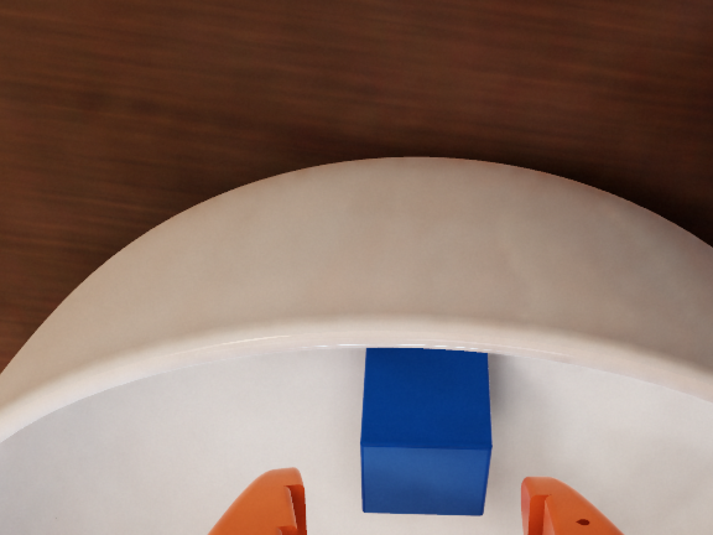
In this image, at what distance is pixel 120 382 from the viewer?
0.317ft

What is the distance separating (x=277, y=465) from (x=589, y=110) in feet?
0.288

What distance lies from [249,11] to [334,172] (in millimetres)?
27

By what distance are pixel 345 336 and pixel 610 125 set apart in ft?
0.212

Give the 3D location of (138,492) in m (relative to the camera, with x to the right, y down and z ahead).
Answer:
(-0.038, 0.040, 0.179)

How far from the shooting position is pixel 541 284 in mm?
96

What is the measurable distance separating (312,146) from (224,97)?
14 mm

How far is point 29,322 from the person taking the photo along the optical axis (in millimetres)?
174

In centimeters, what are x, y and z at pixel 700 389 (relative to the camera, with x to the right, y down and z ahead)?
(3.1, 1.1, 9.1)

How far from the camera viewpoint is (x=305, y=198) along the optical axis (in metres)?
0.113

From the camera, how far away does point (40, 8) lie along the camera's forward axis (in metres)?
0.133

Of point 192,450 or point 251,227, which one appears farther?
point 192,450

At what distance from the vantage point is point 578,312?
93mm

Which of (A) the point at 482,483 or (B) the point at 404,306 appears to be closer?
(B) the point at 404,306

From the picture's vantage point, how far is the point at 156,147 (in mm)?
147

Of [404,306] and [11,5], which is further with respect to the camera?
[11,5]

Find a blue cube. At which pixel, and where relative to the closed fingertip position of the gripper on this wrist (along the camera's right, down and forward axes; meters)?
(435,401), offset (0.004, -0.011, 0.004)

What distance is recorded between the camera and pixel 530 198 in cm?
11.1
